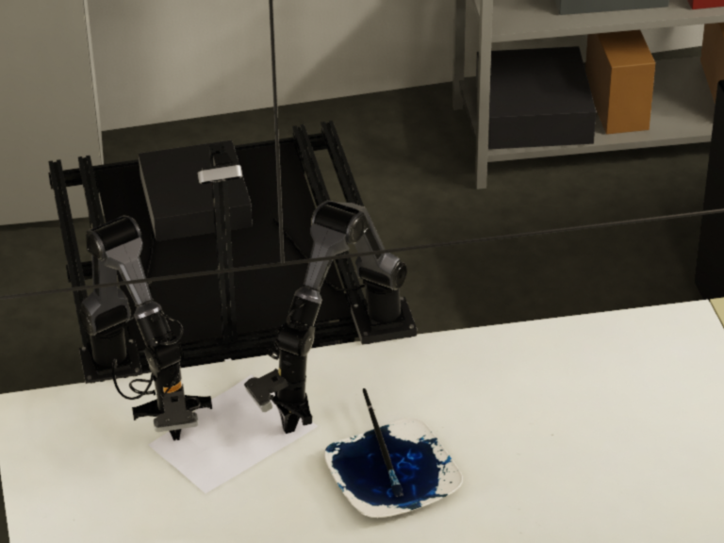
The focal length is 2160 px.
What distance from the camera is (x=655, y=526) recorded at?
14.098 feet

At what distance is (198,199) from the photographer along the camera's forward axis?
5038 mm

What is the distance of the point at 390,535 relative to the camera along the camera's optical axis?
4.28 metres

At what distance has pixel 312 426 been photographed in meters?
4.52

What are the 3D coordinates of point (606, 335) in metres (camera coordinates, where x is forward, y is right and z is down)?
(4.733, 0.536, 0.139)

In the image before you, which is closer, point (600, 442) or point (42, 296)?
point (600, 442)

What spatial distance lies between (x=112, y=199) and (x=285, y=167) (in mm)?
428

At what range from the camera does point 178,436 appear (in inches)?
176.52

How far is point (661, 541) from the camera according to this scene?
13.997ft

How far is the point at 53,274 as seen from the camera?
19.916 feet

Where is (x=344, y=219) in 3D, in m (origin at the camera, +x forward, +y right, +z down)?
(4.370, -0.035, -0.106)

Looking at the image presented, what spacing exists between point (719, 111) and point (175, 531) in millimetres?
1998

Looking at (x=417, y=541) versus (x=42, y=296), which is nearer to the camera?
(x=417, y=541)

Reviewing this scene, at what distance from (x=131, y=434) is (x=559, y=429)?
0.90 meters

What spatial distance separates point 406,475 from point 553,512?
30.9 cm

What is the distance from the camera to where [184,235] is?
5.04 m

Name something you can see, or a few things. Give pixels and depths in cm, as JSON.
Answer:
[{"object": "plate", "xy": [433, 472], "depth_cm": 439.9}, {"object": "black brush", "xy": [383, 447], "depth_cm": 443.1}]

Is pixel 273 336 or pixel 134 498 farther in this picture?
pixel 273 336
